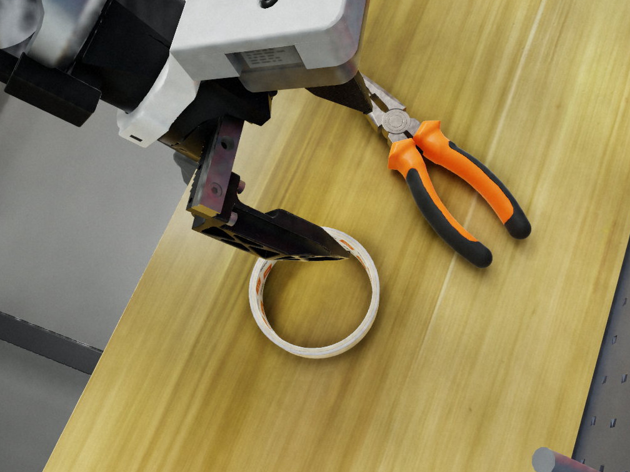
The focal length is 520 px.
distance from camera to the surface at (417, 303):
33.1 centimeters
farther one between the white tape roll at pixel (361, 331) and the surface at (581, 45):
the surface at (581, 45)
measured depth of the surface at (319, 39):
14.5 centimeters
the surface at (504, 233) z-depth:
33.9 centimeters
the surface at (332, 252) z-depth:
23.5 centimeters
